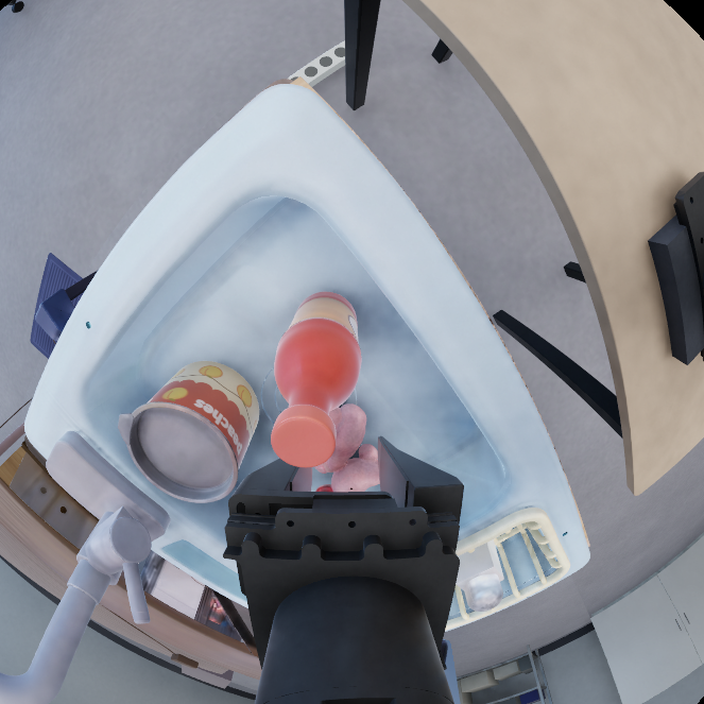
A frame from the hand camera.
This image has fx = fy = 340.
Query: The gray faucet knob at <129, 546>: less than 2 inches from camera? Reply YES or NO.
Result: NO
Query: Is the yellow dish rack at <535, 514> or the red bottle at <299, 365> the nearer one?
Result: red bottle
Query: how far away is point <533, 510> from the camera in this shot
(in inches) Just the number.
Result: 6.6
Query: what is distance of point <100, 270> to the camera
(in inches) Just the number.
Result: 4.6
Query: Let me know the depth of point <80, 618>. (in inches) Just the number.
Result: 3.7
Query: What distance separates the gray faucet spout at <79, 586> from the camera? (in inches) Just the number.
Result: 4.2
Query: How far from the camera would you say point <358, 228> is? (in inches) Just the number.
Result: 4.5
